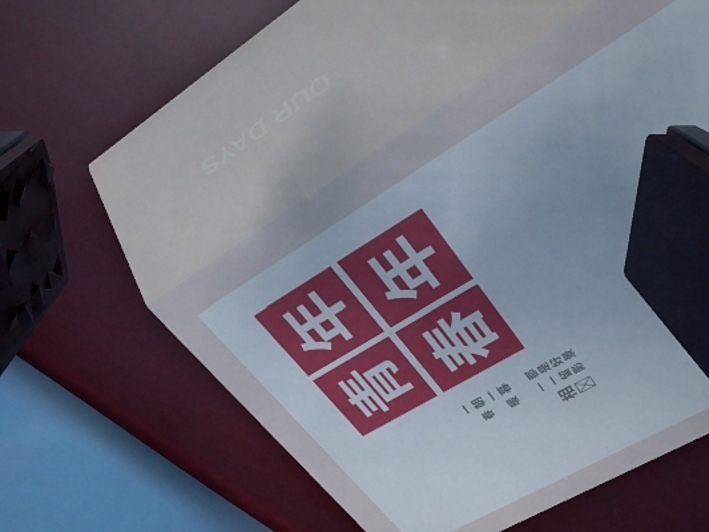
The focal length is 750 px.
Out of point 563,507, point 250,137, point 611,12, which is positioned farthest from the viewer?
point 563,507

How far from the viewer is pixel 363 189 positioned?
0.639 feet

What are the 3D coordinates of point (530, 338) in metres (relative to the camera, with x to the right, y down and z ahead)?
(0.050, 0.021, 0.215)

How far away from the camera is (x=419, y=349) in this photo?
21.8cm

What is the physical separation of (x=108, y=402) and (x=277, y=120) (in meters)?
0.12

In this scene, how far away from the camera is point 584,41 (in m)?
0.18

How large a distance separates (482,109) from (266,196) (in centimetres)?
6.0

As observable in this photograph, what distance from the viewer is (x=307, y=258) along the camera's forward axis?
205 mm

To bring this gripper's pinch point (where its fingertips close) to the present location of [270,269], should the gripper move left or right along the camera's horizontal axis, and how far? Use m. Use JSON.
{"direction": "left", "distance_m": 0.022}

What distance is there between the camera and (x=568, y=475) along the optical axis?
0.24m

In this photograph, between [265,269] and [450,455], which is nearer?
[265,269]

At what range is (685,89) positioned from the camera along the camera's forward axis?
181mm

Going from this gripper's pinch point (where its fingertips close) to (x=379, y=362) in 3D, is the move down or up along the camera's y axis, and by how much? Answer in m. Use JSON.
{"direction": "down", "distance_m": 0.035}

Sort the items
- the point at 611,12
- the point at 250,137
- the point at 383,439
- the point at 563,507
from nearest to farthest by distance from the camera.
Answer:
the point at 611,12 → the point at 250,137 → the point at 383,439 → the point at 563,507

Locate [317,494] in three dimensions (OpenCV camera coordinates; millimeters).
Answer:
(-13, 82, 270)

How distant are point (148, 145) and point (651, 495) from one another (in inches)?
7.90

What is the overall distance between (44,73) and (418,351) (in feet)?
0.44

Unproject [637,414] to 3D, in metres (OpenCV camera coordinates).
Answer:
(0.085, 0.044, 0.227)

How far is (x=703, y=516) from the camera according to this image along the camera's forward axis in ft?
0.85

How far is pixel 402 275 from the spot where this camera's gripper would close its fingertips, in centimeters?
11.2

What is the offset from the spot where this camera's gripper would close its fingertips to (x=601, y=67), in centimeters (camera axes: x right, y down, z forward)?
(5.9, -4.0, 8.3)

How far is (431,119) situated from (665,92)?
0.06 metres

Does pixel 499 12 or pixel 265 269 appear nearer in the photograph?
pixel 499 12

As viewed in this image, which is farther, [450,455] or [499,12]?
[450,455]

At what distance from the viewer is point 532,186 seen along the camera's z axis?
19.3 cm

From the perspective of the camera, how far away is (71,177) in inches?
8.97
